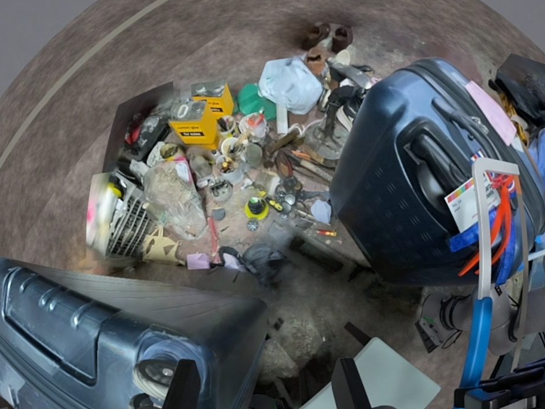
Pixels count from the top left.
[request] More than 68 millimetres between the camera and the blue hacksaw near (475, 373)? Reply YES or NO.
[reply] YES
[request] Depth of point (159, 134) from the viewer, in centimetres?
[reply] 105 centimetres
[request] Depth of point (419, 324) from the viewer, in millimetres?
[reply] 729 millimetres
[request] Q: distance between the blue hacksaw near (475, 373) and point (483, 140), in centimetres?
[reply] 30 centimetres
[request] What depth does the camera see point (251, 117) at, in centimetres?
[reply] 98 centimetres
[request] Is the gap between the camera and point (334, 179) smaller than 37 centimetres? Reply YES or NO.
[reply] NO
